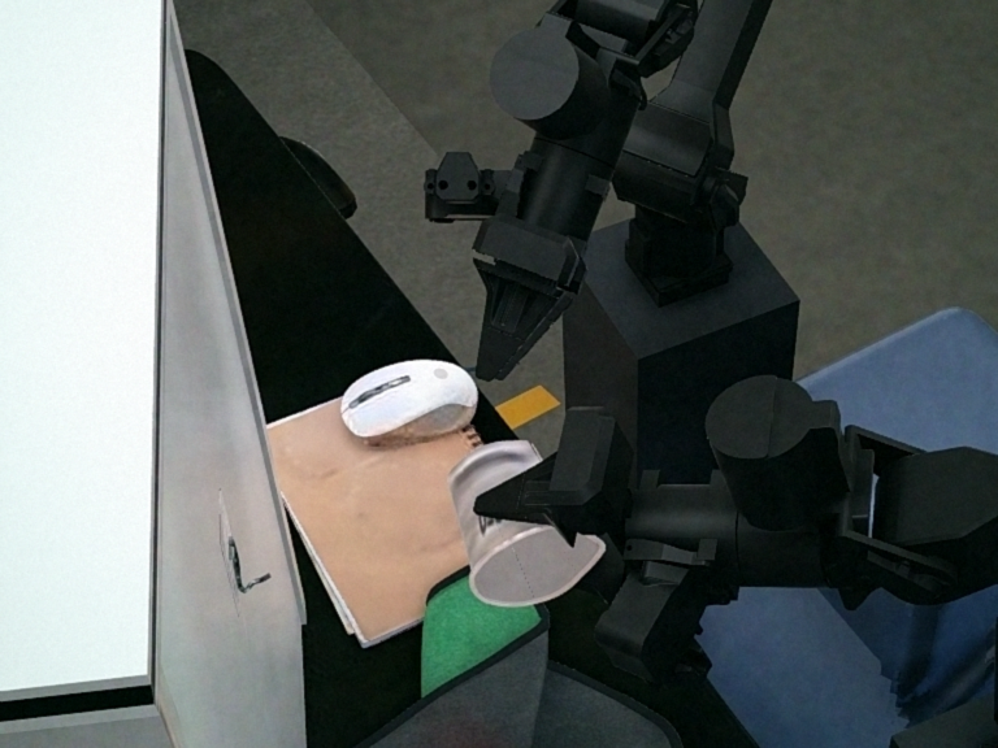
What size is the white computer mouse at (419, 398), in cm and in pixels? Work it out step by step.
True size ≈ 9.9 cm
Endpoints: (343, 418), (475, 385)
Apparent size = √((475 − 343)² + (418 − 385)²) = 136 px
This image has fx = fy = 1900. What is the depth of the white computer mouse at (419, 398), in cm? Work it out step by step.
Depth = focal length × true size / apparent size = 1900 × 9.9 / 136 = 138.3 cm
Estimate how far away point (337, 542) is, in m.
1.321
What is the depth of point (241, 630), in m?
0.906
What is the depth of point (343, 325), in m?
1.470
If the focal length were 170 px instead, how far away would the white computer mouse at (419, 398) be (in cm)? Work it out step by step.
Depth = focal length × true size / apparent size = 170 × 9.9 / 136 = 12.4 cm
